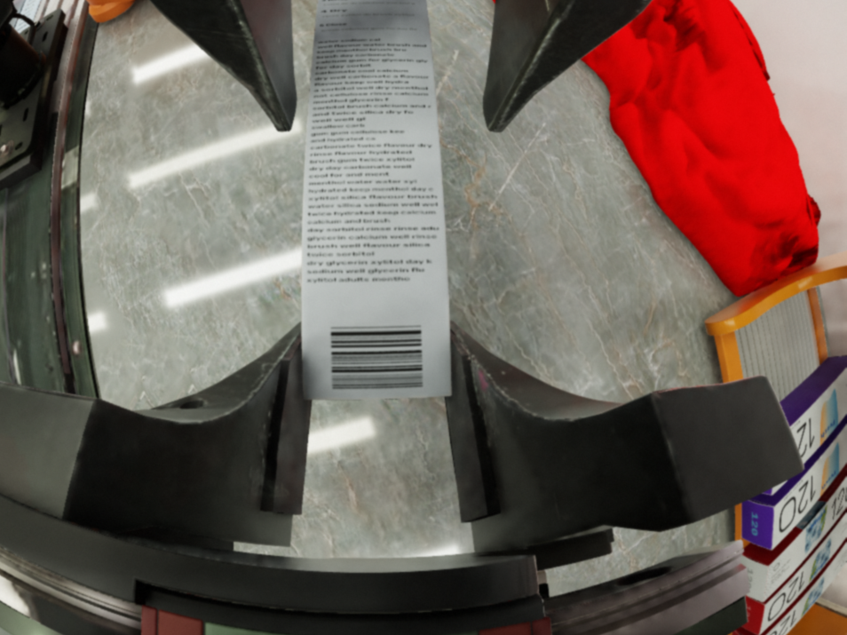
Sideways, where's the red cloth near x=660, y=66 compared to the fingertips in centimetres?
24 centimeters to the right

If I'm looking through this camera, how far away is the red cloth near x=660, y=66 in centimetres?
25 centimeters

